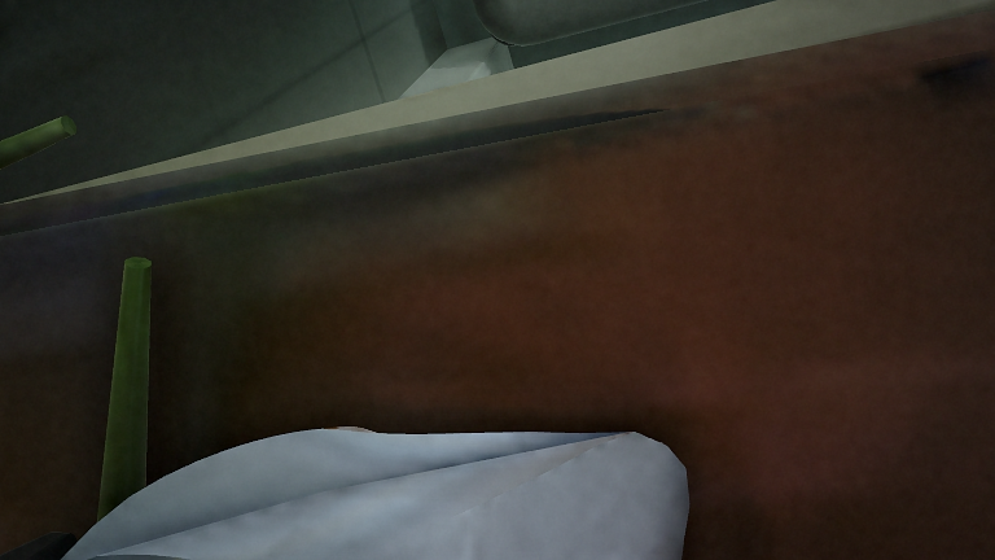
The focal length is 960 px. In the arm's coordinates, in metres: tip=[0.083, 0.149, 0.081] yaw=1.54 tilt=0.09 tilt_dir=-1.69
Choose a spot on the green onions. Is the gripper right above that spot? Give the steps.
Green onions: pixel (45, 138)
Spot straight below the gripper: (436, 552)
Error right in the picture ≈ -0.059 m
Error up in the picture ≈ 0.045 m
Picture right, in the arm's axes = (cos(yaw), sin(yaw)) = (cos(1.54), sin(1.54)) = (0.031, 1.000)
Picture up, in the arm's axes = (-sin(yaw), cos(yaw)) = (-1.000, 0.031)
Move = error right × picture right + error up × picture up = -0.059 × (0.031, 1.000) + 0.045 × (-1.000, 0.031) = (-0.047, -0.058) m
Goal = tip + move = (0.083, 0.149) + (-0.047, -0.058) = (0.036, 0.091) m
Distance to move = √((-0.047)² + (-0.058)²) = 0.075 m
Lined up (within 0.02 m)? 0.075 ≥ 0.02, so no
